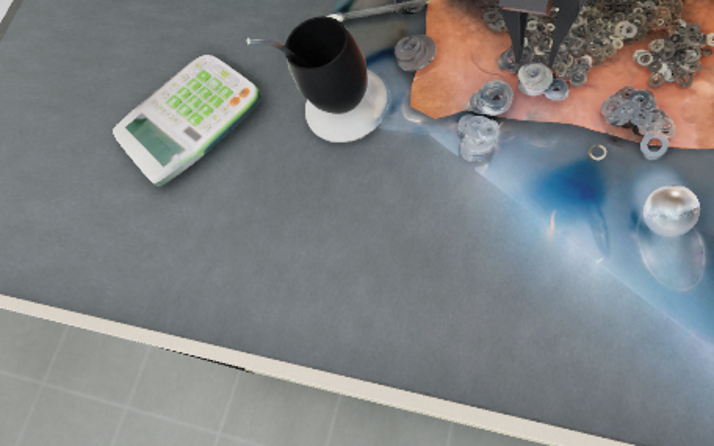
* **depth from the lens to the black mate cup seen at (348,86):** 60 centimetres.
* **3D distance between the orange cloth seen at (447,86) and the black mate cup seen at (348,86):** 13 centimetres.
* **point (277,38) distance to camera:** 77 centimetres.
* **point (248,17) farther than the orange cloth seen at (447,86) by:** 15 centimetres.
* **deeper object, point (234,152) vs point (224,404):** Point (224,404).
